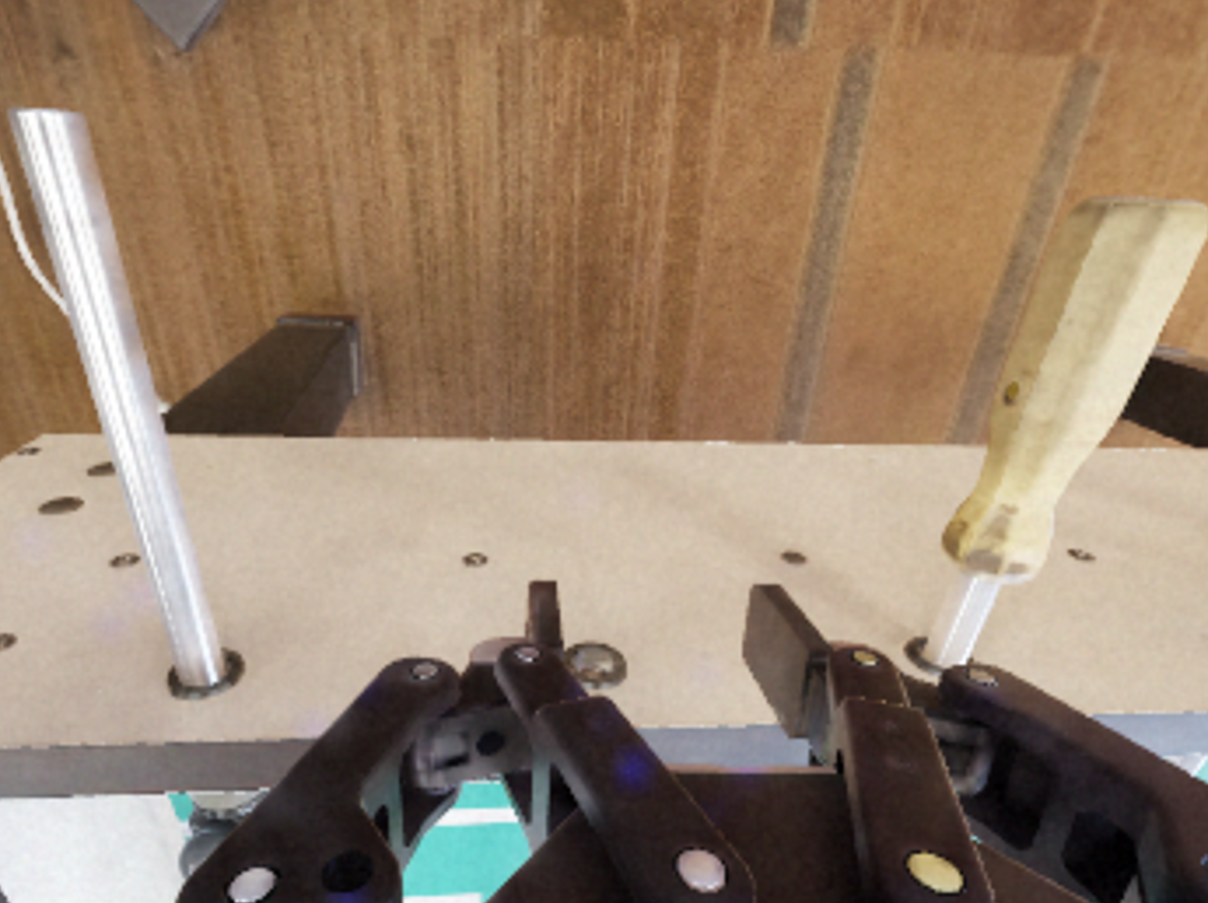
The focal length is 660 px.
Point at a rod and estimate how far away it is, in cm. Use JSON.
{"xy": [1094, 302], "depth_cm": 19.7}
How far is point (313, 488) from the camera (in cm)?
40.0
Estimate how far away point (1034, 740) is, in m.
0.105
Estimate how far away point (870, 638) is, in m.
0.293
